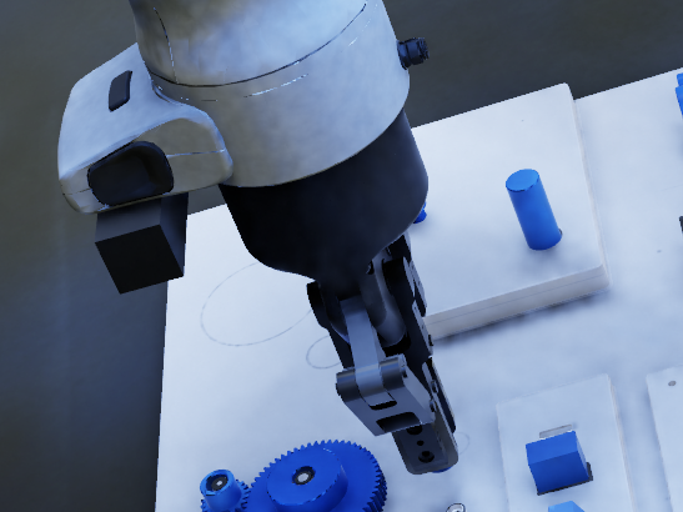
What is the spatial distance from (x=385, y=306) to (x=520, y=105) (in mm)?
306

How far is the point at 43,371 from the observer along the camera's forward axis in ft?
3.728

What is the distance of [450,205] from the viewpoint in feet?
3.591

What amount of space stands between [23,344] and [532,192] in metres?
0.289

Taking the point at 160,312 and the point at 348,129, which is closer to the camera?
the point at 348,129

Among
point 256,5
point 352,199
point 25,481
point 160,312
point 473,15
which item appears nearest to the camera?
point 256,5

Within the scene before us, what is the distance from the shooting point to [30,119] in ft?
4.350

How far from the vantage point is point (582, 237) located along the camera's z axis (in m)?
1.042

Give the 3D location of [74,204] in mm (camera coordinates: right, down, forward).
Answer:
(-97, -19, 832)

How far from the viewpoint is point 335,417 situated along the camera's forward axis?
1.026 meters

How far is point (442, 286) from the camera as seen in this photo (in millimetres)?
1049

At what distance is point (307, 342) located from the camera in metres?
1.074

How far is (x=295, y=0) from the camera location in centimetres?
77.9

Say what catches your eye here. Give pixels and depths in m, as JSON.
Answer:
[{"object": "blue peg", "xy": [528, 209], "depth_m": 1.030}]

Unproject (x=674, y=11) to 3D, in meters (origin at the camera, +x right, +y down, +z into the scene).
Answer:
(0.174, -0.128, 1.192)

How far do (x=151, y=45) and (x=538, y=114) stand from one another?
365mm

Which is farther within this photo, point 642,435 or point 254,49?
point 642,435

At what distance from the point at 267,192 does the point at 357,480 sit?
0.633 feet
